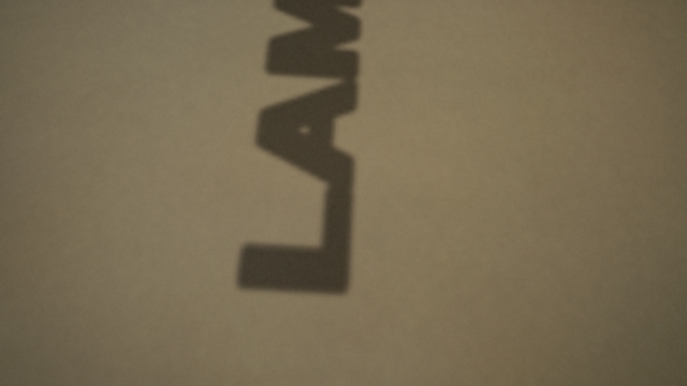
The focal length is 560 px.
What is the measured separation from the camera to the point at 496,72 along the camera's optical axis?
0.075 m

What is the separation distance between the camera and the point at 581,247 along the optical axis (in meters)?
0.065

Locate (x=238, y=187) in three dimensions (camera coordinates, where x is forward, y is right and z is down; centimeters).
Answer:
(6.6, -1.2, -0.1)

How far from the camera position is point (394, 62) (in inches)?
2.96

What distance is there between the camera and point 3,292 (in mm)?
60

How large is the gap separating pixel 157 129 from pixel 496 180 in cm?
4.2

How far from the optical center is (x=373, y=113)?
0.235 feet

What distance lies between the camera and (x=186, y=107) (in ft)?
0.232

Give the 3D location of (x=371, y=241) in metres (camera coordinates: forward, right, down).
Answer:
(0.064, 0.003, 0.006)

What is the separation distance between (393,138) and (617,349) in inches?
1.36

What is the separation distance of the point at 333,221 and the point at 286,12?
0.104 ft

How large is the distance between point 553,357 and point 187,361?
38 millimetres

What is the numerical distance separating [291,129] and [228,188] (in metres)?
0.011

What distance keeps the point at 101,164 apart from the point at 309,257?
1.08 inches

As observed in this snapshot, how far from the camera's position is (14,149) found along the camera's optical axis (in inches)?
2.64

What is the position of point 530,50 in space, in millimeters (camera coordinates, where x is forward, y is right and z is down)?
(77, 26, -19)

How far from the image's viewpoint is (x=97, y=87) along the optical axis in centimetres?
7.1

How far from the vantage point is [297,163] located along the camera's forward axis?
68 millimetres
